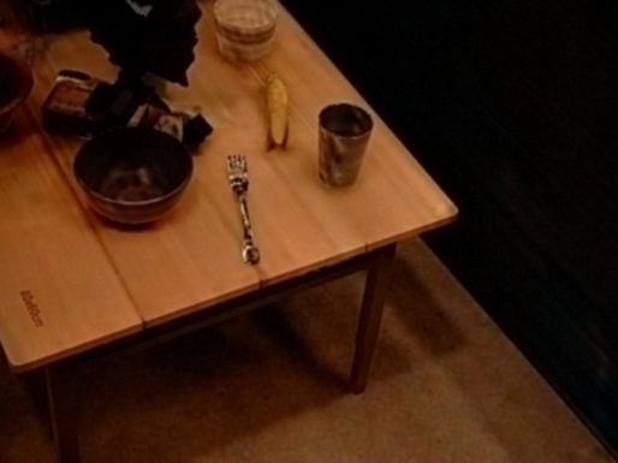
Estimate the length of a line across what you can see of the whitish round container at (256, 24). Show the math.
Real size ≈ 8.6 cm
Endpoints: (216, 28), (275, 28)
Size in pixels = 275 − 216 = 59 px
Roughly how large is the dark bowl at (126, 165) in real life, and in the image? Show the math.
Real size ≈ 13.8 cm
Endpoints: (74, 174), (191, 174)
Size in pixels = 191 − 74 = 117 px
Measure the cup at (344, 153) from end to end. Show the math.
Real size ≈ 11.8 cm
Endpoints: (343, 191), (346, 103)
Size in pixels = √((346 − 343)² + (191 − 103)²) = 88 px
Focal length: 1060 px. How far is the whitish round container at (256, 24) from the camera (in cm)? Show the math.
Depth = focal length × real size / size in pixels = 1060 × 8.6 / 59 = 154.5 cm
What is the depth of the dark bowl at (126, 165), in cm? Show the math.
Depth = focal length × real size / size in pixels = 1060 × 13.8 / 117 = 125.0 cm
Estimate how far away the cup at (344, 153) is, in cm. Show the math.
Depth = focal length × real size / size in pixels = 1060 × 11.8 / 88 = 142.1 cm
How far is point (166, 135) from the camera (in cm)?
136.7
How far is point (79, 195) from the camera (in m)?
1.355
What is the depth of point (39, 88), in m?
1.489
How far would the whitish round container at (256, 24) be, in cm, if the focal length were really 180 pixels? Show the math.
Depth = focal length × real size / size in pixels = 180 × 8.6 / 59 = 26.2 cm
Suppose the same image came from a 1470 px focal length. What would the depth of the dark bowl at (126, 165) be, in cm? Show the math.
Depth = focal length × real size / size in pixels = 1470 × 13.8 / 117 = 173.4 cm
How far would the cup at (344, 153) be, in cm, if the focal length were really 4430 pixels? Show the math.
Depth = focal length × real size / size in pixels = 4430 × 11.8 / 88 = 594.0 cm
